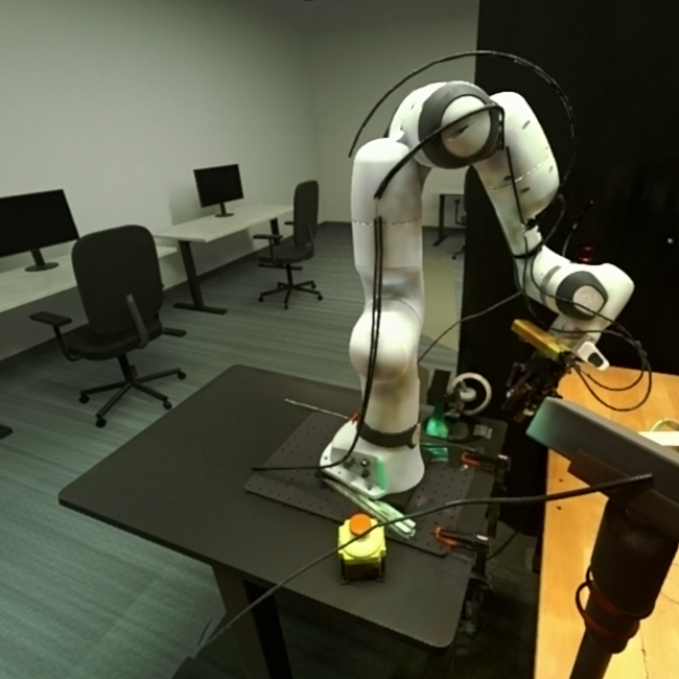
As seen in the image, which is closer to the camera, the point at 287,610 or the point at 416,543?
the point at 416,543

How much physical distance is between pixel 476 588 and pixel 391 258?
634 mm

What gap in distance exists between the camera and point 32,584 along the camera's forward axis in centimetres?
179.3

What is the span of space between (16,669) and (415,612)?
157.2 cm

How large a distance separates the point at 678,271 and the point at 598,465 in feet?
3.86

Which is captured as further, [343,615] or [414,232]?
[343,615]

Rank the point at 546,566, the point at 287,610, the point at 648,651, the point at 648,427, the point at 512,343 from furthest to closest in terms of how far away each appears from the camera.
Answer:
the point at 287,610 → the point at 512,343 → the point at 648,427 → the point at 546,566 → the point at 648,651

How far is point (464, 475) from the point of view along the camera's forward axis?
92.3 centimetres

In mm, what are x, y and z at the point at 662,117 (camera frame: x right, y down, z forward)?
(810, -551, 1012)

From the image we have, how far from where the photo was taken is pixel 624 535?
0.864 ft

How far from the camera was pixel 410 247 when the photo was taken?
25.89 inches

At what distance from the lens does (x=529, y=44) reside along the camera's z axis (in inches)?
41.67

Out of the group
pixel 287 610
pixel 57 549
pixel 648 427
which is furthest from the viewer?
pixel 57 549

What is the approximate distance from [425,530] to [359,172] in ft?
2.12

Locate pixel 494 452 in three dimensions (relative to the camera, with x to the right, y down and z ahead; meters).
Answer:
(0.379, 0.271, 0.995)

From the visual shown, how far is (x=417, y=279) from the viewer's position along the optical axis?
2.361ft

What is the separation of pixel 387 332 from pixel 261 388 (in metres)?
0.77

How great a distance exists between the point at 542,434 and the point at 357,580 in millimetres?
562

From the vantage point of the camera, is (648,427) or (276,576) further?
(648,427)

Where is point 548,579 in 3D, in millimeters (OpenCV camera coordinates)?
(360, 406, 691)

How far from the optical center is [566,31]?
3.350 ft

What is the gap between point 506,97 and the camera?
61.1cm

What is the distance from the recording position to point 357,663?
4.529 ft
